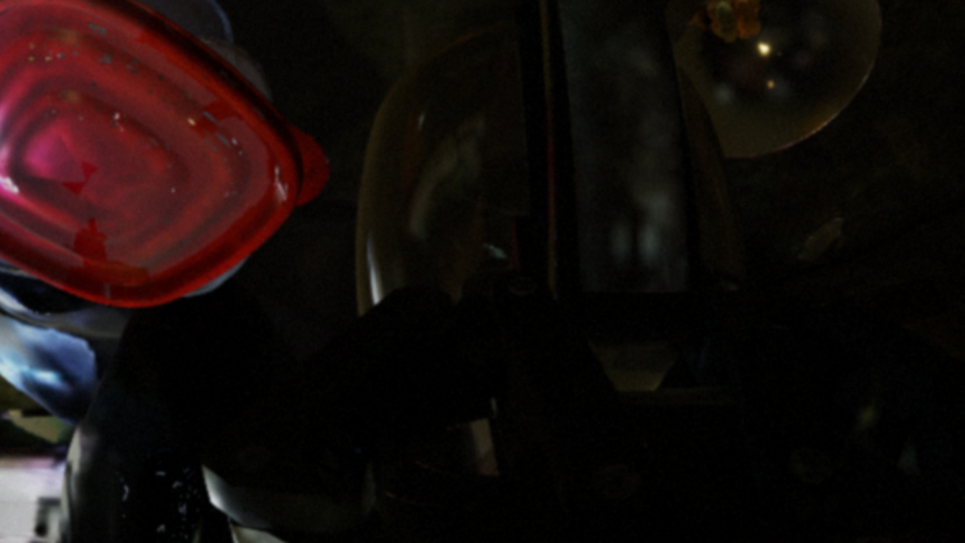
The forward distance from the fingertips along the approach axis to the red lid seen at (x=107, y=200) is 6.5 centimeters.
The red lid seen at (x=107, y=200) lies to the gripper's left.
